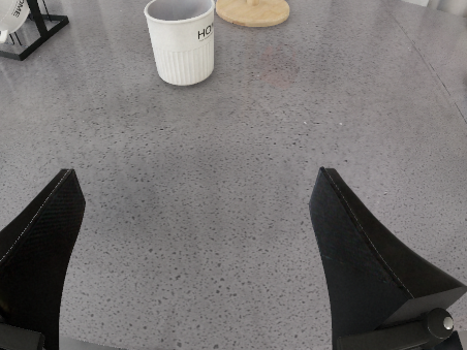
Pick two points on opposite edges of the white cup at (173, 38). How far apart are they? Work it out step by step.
Physical size ~ 7.4 cm
Edge pixels: (150, 38), (213, 38)
Apparent size = 213 - 150 = 63 px
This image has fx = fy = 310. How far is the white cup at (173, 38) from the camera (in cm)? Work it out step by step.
Depth = focal length * physical size / apparent size = 310 * 7.4 / 63 = 36.4 cm
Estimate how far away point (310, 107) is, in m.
0.363
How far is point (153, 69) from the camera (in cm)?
41.6
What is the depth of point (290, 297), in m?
0.234
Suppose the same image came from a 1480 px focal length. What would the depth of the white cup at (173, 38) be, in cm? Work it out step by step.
Depth = focal length * physical size / apparent size = 1480 * 7.4 / 63 = 173.8 cm
